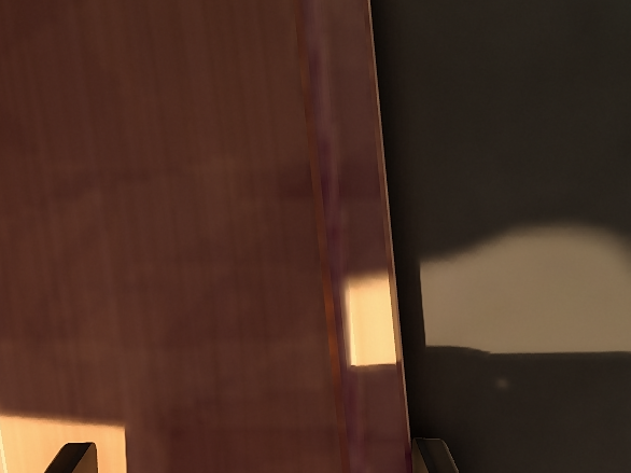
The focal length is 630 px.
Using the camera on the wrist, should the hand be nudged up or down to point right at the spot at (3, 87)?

up

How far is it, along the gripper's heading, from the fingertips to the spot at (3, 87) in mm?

about 6 millimeters

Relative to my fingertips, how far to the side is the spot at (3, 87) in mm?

left: 61 millimeters

